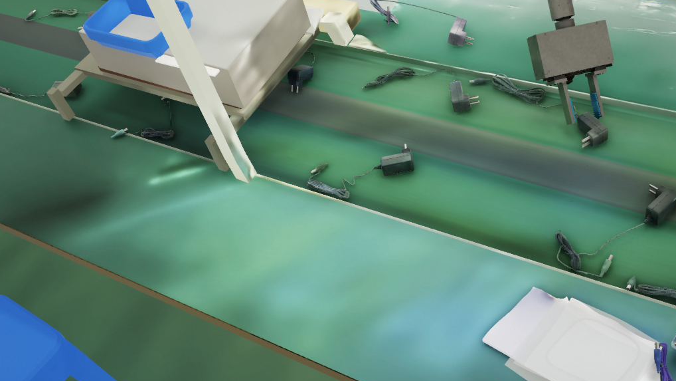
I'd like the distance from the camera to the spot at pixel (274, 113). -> 1.80 metres
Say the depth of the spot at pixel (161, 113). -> 1.90 metres
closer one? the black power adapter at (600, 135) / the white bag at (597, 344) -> The white bag
